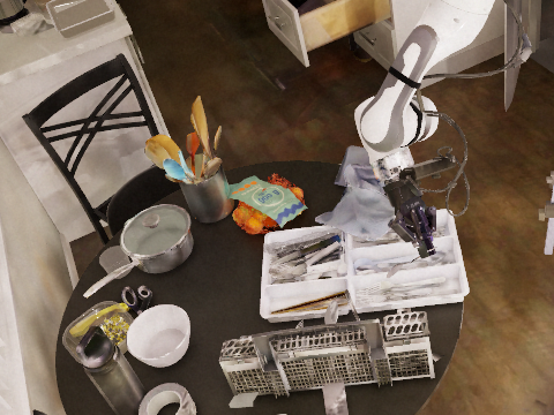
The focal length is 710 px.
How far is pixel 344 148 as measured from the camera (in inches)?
131.14

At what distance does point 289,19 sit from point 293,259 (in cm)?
160.9

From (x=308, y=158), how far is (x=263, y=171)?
3.826 feet

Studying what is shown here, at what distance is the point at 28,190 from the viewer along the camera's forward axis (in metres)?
2.947

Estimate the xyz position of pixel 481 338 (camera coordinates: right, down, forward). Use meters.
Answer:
(0.710, 0.454, 2.443)

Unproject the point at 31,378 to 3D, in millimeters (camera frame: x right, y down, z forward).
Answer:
(-626, 437, 1805)

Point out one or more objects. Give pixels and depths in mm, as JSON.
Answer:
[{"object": "chair", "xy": [142, 183], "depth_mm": 2707}, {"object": "white bowl", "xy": [151, 344], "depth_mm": 1786}, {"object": "dishwasher cutlery basket", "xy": [276, 371], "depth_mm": 1545}, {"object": "blue cooking spoon", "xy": [178, 173], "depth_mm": 1927}, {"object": "dark metal water bottle", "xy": [110, 370], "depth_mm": 1515}, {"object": "white cutlery tray", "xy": [283, 297], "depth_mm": 1805}]

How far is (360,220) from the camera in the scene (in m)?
1.856

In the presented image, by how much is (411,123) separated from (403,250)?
510 millimetres

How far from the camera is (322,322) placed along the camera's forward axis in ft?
5.675

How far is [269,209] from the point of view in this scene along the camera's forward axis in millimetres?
1969

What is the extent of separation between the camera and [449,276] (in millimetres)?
1732

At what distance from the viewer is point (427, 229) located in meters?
1.510

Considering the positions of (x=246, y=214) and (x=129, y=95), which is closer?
(x=246, y=214)

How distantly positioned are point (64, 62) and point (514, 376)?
6.593 feet

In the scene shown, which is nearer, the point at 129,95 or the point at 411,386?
the point at 411,386

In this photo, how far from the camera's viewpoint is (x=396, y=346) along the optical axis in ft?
4.840

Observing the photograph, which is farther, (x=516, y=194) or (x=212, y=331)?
(x=516, y=194)
